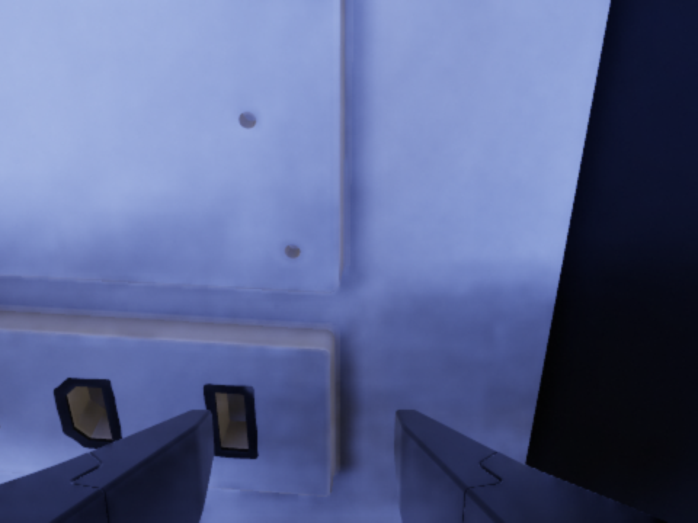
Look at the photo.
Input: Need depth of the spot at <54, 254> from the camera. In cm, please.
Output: 16.7 cm
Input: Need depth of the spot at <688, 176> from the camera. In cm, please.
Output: 16.2 cm
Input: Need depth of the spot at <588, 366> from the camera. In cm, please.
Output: 19.0 cm
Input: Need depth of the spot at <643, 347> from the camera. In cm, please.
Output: 18.6 cm
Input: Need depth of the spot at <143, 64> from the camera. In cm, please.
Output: 14.2 cm
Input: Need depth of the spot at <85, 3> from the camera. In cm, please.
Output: 13.7 cm
